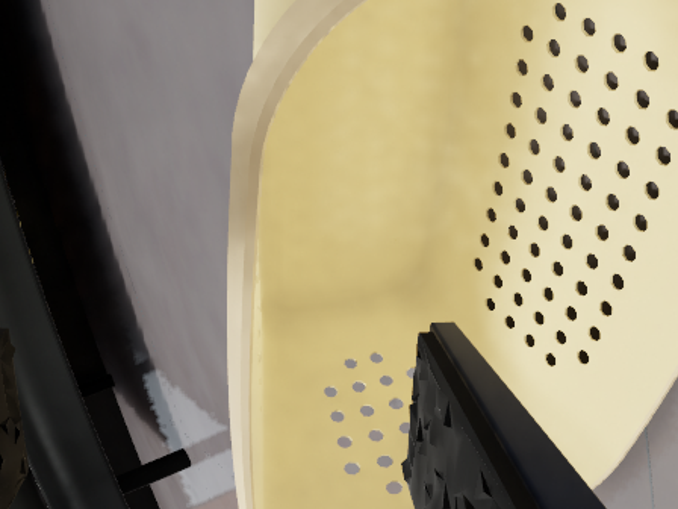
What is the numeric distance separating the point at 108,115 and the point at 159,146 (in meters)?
0.18

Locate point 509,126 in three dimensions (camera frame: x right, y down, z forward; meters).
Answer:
(0.062, -0.045, 0.243)

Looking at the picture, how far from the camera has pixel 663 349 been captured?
20.9 cm

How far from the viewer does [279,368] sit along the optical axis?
0.28m

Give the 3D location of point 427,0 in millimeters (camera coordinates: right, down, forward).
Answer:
(32, -87, 229)

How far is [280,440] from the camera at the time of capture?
0.840 feet

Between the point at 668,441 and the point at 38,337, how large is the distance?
2.703ft

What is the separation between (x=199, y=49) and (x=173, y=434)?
2.519 feet

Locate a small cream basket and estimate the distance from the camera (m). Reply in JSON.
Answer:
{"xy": [362, 179], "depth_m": 0.270}

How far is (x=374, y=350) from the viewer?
11.78 inches

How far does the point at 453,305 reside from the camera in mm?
301

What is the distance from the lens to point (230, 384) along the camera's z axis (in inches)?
5.61

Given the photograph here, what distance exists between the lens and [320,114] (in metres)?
0.24

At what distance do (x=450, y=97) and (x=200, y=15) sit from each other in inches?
9.59

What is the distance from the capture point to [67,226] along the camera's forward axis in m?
1.36
